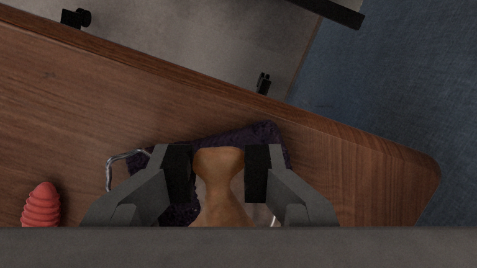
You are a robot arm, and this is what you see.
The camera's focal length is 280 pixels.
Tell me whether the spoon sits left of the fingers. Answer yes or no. Yes
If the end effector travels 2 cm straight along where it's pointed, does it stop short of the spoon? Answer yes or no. Yes
